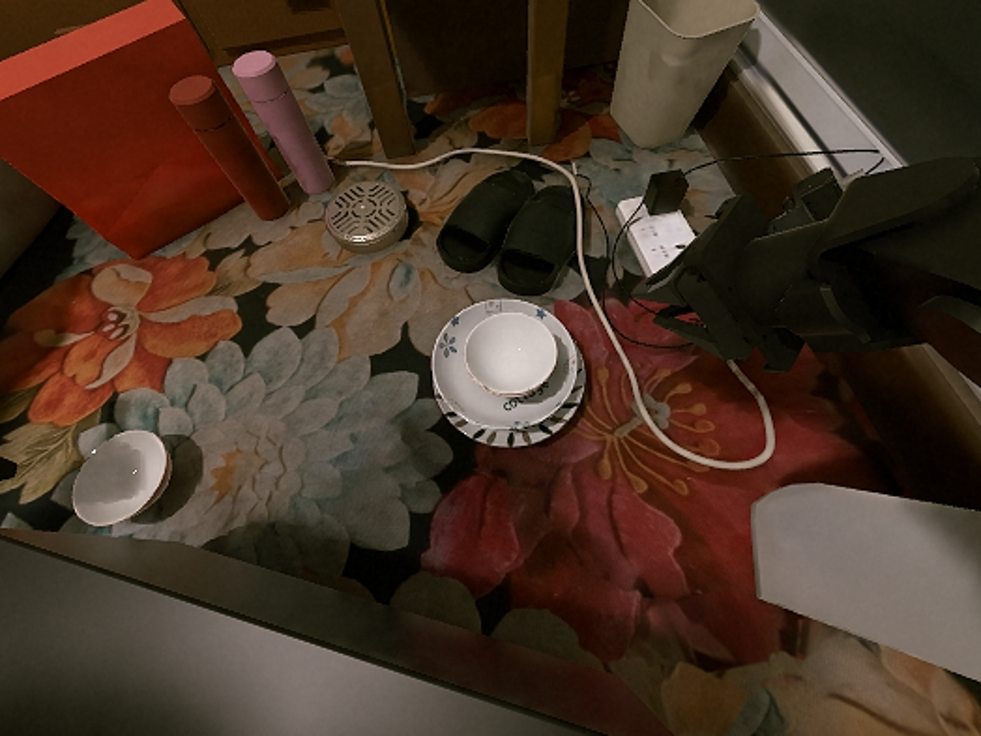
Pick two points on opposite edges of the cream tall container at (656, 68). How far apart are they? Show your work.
Physical size ≈ 16.9 cm
Edges: (625, 25), (715, 82)
Apparent size = √((715 − 625)² + (82 − 25)²) = 107 px
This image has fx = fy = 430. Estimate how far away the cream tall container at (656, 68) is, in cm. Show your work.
Depth = focal length × physical size ÷ apparent size = 430 × 16.9 ÷ 107 = 67.9 cm
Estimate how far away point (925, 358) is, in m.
0.473
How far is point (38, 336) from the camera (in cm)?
69.0
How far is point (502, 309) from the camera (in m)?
0.595
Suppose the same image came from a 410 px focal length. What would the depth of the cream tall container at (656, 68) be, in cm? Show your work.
Depth = focal length × physical size ÷ apparent size = 410 × 16.9 ÷ 107 = 64.8 cm
